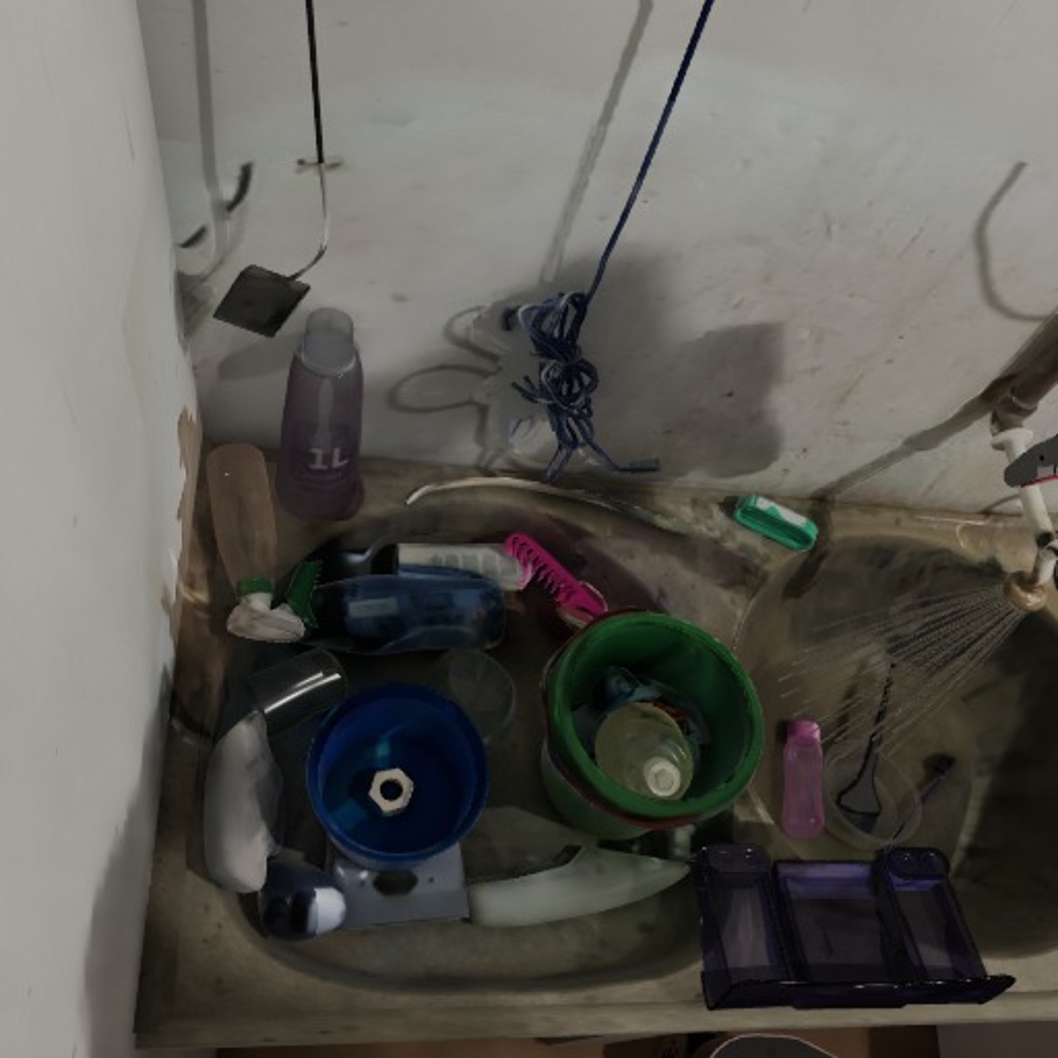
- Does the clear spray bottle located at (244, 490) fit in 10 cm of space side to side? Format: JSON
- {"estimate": true}
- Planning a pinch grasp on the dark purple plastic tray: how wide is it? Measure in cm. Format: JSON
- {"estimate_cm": 13.3}
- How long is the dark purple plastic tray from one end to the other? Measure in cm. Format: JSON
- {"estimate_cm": 25.6}
